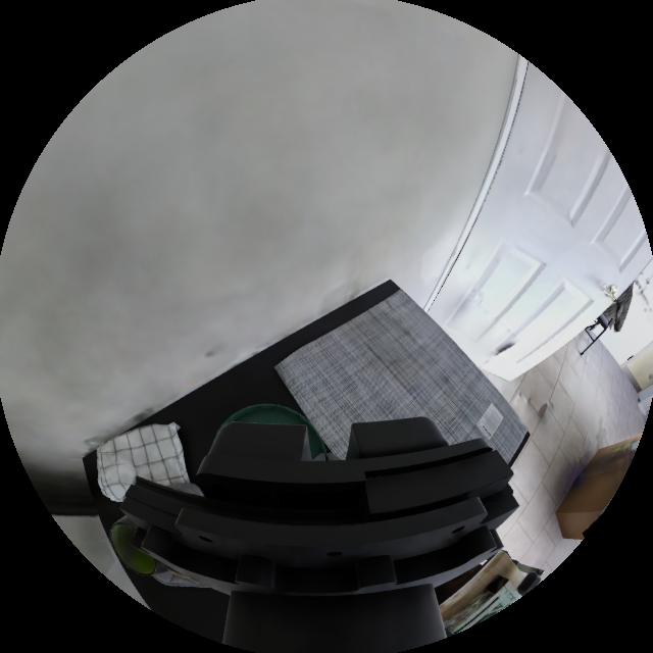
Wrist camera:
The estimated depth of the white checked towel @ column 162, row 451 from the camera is 29.1 cm.
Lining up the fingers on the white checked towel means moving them 28.5 cm left and 17.0 cm down.
